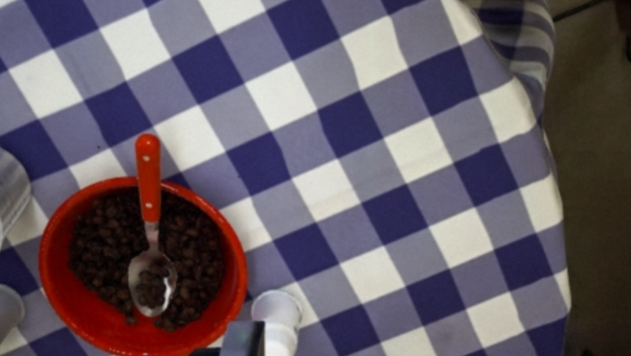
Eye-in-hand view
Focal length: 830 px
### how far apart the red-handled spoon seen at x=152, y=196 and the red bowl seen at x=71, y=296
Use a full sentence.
The red-handled spoon seen at x=152, y=196 and the red bowl seen at x=71, y=296 sit about 128 millimetres from each other.

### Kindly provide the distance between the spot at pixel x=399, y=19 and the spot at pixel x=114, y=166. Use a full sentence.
The vector from the spot at pixel x=399, y=19 to the spot at pixel x=114, y=166 has a length of 258 millimetres.

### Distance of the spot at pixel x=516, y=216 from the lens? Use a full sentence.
The estimated depth of the spot at pixel x=516, y=216 from the camera is 684 millimetres.

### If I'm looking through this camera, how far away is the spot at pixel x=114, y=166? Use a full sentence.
The spot at pixel x=114, y=166 sits 676 millimetres from the camera.

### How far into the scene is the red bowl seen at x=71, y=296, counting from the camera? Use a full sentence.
From the look of it, the red bowl seen at x=71, y=296 is 676 millimetres from the camera.

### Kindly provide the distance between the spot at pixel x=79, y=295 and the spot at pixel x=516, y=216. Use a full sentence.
As the crow flies, the spot at pixel x=79, y=295 to the spot at pixel x=516, y=216 is 367 millimetres.

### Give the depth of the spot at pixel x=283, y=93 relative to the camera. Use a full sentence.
The camera is separated from the spot at pixel x=283, y=93 by 649 millimetres.

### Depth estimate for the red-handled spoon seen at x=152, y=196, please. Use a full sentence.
In this image, the depth of the red-handled spoon seen at x=152, y=196 is roughly 616 millimetres.

